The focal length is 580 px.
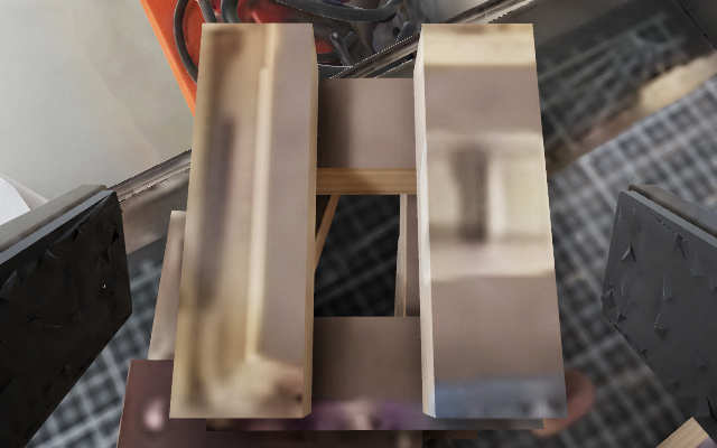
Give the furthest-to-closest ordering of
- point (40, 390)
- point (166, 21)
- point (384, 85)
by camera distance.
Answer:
1. point (166, 21)
2. point (384, 85)
3. point (40, 390)

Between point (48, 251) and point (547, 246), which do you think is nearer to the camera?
point (48, 251)

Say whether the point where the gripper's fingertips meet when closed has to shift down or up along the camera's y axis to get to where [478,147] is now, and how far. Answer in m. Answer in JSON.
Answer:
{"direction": "up", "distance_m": 0.018}

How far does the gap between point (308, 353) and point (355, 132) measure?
1.80 inches

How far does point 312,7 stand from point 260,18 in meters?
0.113

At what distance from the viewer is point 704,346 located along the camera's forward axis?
70mm

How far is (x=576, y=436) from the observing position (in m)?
0.152

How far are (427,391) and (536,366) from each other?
0.019m

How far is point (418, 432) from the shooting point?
11.8 centimetres

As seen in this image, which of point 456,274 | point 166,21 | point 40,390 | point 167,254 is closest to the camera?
point 40,390

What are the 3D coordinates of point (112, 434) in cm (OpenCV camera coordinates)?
(-6.5, 5.5, 15.2)

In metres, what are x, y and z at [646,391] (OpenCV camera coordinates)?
(0.078, 0.045, 0.155)

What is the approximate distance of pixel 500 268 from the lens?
9.3cm

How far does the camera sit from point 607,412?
0.153m

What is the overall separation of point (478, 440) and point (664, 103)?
0.116m

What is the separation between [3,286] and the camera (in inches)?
2.49

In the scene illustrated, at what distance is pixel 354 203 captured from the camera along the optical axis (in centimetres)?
16.9

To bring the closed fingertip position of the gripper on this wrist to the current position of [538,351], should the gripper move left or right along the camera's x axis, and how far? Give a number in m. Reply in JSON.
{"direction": "right", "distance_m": 0.026}

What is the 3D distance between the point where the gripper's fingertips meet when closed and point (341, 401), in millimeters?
28

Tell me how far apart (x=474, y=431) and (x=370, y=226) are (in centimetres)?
6.2

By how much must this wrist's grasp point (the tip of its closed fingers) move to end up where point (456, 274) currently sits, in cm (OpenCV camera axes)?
(1.4, 0.3, -0.5)

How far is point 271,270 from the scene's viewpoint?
3.64 inches

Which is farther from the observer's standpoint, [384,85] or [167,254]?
[167,254]

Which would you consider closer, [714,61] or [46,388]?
[46,388]

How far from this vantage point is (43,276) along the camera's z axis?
2.81 inches

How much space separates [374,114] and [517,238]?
41mm

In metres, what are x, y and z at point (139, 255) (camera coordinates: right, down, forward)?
(-0.063, 0.009, 0.165)
